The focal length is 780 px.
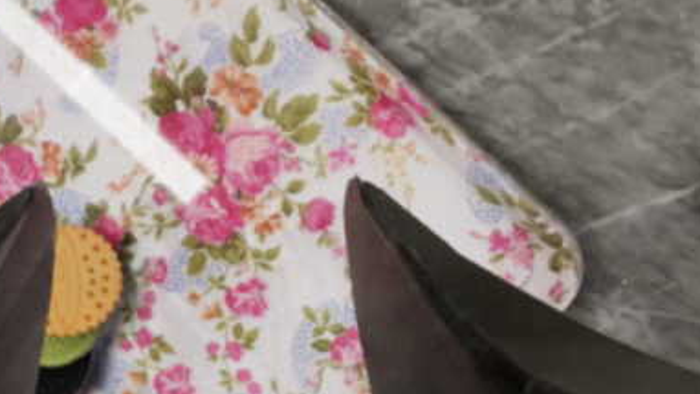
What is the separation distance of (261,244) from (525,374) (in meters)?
0.279

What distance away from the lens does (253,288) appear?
0.352m

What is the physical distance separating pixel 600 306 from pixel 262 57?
0.174 m

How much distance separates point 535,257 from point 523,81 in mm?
73

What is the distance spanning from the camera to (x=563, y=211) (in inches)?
13.52

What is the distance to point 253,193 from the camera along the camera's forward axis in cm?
34.8

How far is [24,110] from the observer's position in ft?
1.156

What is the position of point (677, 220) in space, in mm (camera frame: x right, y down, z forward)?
(127, 8, 341)

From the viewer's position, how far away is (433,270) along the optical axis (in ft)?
0.338

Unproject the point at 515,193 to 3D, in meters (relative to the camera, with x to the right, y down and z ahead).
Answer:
(0.064, -0.002, 0.326)

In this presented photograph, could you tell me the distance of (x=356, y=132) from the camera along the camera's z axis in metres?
0.342

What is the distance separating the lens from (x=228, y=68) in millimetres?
343

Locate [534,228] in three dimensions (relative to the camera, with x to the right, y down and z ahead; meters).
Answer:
(0.072, 0.012, 0.334)

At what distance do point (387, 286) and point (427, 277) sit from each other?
18mm

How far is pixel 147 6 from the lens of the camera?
34.3 cm

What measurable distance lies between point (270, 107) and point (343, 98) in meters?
0.032

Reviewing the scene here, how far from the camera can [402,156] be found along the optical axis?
0.341m
